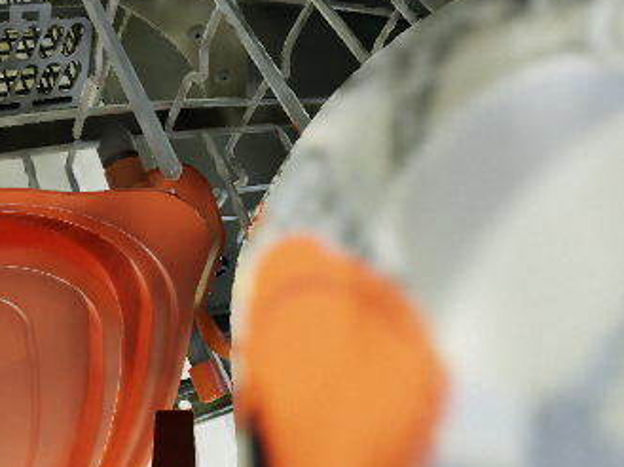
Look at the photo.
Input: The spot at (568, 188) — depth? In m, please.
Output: 0.053 m.
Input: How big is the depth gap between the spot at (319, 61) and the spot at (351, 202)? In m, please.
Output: 0.601 m.
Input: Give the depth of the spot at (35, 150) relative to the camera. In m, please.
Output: 0.206 m.
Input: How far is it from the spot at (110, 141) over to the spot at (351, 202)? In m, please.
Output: 0.177 m.
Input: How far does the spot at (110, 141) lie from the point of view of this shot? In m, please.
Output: 0.222 m.
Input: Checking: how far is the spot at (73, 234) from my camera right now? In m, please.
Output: 0.096 m.
